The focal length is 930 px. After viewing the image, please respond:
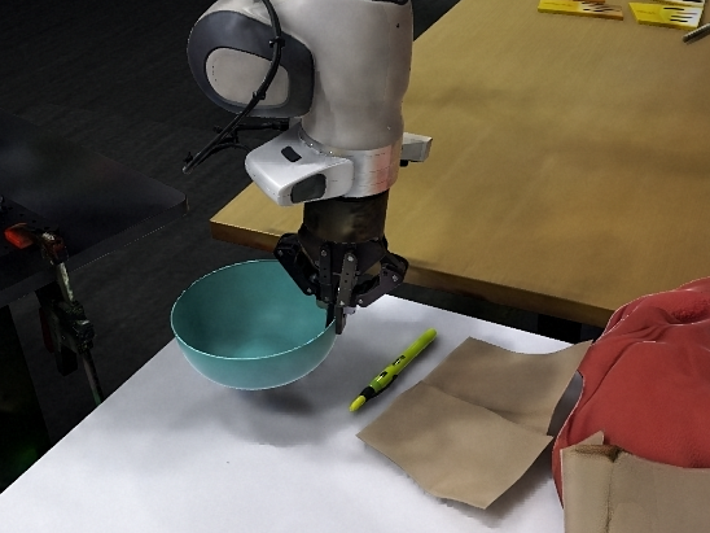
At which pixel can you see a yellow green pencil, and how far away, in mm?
(429, 336), 1032 mm

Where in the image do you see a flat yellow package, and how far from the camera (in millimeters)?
(657, 12), 1930 millimeters

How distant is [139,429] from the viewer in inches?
37.19

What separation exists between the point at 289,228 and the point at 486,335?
359mm

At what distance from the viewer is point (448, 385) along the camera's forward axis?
96.3 cm

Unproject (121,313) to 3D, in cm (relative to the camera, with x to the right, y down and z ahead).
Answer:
(-59.9, 11.9, 237.5)

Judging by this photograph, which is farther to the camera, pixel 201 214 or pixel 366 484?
pixel 201 214

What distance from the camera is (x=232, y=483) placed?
2.873 ft

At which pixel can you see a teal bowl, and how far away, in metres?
[217, 333], 0.984 metres

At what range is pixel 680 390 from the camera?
0.817m

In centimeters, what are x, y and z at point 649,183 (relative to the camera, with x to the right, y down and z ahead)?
(42.6, -12.0, 133.5)

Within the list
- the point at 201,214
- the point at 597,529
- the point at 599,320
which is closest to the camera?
the point at 597,529

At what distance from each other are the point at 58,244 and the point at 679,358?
2.077ft

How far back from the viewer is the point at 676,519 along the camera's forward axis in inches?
28.71

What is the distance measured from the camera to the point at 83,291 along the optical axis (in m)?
2.470

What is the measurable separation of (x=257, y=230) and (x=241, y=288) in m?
0.287

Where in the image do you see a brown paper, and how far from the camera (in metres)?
[459,414], 0.911 metres

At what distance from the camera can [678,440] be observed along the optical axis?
0.779m

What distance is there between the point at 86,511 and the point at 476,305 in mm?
1573

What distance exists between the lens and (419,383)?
959 mm

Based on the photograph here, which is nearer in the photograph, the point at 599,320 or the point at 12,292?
the point at 12,292
